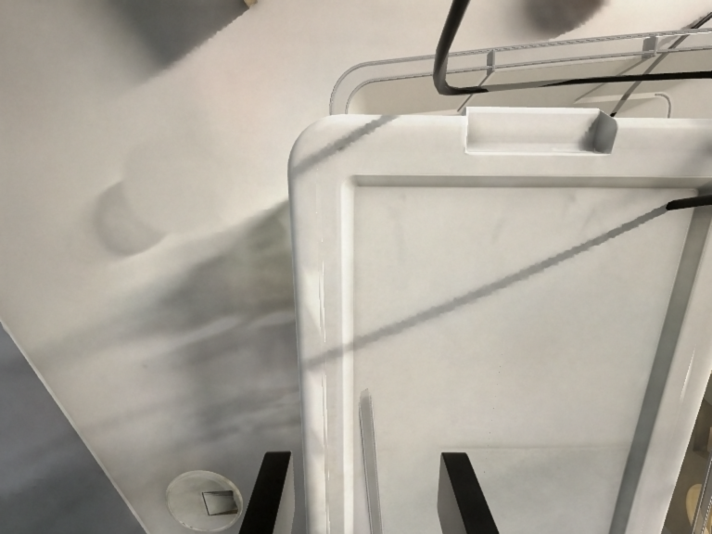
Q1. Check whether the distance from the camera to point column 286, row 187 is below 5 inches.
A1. No

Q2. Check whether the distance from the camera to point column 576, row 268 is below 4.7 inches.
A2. No

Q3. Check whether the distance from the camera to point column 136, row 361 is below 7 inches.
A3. No

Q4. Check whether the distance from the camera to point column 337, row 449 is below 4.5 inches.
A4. No

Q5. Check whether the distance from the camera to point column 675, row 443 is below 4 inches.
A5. No

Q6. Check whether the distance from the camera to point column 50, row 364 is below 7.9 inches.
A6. No

